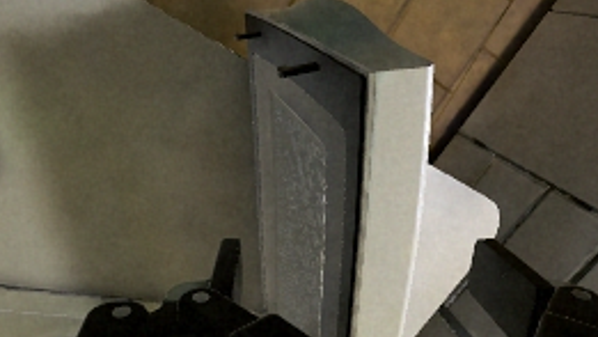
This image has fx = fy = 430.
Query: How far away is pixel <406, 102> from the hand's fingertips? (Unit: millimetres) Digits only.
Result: 88
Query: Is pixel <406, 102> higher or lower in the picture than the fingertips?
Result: higher
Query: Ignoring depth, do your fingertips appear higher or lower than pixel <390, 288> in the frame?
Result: higher
